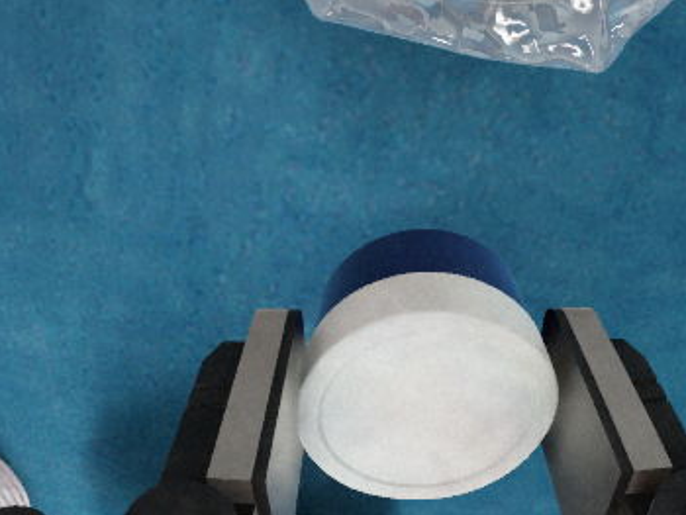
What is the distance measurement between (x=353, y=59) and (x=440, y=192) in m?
0.041

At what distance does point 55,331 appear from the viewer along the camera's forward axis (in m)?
0.192

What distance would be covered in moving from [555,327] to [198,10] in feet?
0.357

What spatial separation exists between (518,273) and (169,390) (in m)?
0.116

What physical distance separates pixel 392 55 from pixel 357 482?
0.317 feet

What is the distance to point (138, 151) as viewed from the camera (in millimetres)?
160

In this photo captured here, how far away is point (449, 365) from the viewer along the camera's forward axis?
0.279 ft

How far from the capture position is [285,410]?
80mm

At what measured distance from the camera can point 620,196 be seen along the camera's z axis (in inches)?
6.17

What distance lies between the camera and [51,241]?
0.176 m

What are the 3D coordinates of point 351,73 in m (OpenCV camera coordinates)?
(0.002, -0.044, 0.147)

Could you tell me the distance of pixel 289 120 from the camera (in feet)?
0.505

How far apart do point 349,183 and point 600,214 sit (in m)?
0.068

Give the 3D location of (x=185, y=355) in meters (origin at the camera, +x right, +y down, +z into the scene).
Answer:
(-0.049, 0.030, 0.192)

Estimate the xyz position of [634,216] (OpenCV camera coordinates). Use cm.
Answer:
(7.9, -1.1, 15.9)

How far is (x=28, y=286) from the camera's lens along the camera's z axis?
0.184m

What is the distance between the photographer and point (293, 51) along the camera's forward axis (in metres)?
0.145

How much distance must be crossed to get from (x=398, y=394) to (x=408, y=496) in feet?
0.072
